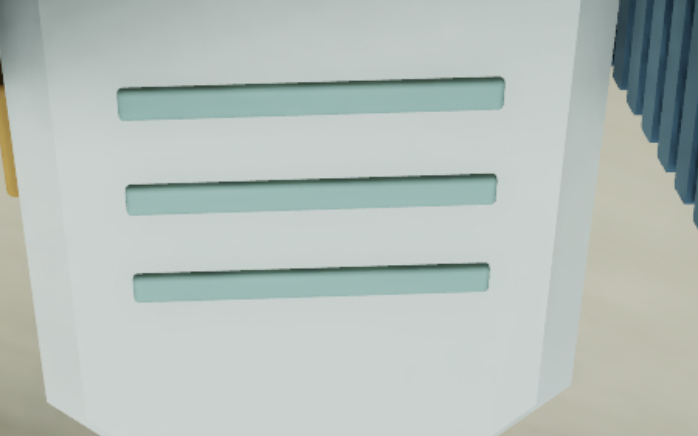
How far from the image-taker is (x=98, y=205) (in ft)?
0.356

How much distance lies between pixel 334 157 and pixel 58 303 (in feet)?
0.080

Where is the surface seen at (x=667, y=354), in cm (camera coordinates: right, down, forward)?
(5.0, 2.1, 25.0)

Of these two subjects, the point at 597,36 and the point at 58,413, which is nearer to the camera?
the point at 597,36

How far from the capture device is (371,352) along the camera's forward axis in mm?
119

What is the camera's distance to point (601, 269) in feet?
0.779

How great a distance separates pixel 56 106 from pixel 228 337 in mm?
24

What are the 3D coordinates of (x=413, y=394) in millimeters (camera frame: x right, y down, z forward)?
(5, 14, 122)

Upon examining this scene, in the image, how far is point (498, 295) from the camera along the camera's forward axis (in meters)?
0.116

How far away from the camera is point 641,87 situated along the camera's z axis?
10.5 cm

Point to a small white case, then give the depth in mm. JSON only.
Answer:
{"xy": [391, 266], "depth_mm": 114}

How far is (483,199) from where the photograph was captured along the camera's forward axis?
0.360ft

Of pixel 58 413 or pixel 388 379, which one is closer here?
pixel 388 379

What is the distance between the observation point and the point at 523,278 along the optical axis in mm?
115

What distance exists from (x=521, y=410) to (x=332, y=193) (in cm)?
2.7

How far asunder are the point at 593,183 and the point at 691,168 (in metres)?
0.021

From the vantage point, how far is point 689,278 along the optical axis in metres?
0.239
